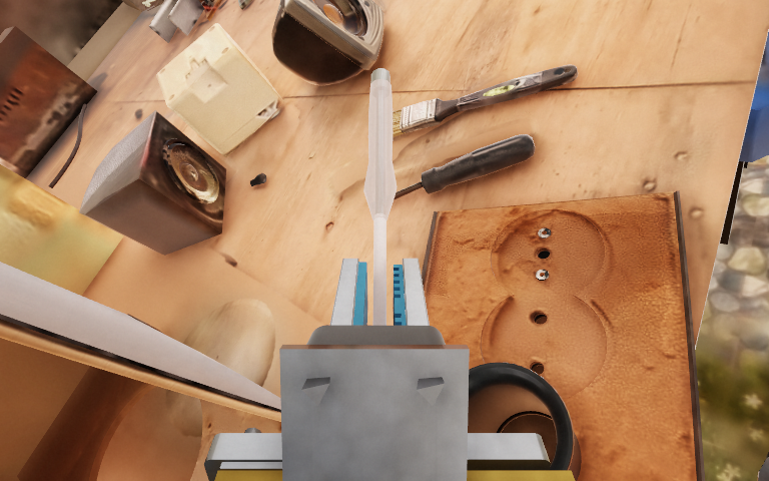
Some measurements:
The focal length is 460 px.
left/right distance from the fingertips to the paint brush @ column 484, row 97
Tell me briefly. Answer: Roughly 8 cm to the right for the paint brush.
Approach-axis distance from fingertips to the small dark grey speaker @ column 154, row 196, please. Tell me briefly. Answer: Still 24 cm.
Is the small dark grey speaker @ column 154, row 196 leftward or rightward of the gripper? Tell me briefly. Answer: Left, judging by the image.
how far is the black screwdriver @ column 453, row 174 away from the gripper tips
Tell me briefly. Answer: It measures 20 cm.
I need the distance between the fingertips and the cream box @ column 197, row 82. Tell me briefly. Answer: 41 cm away.
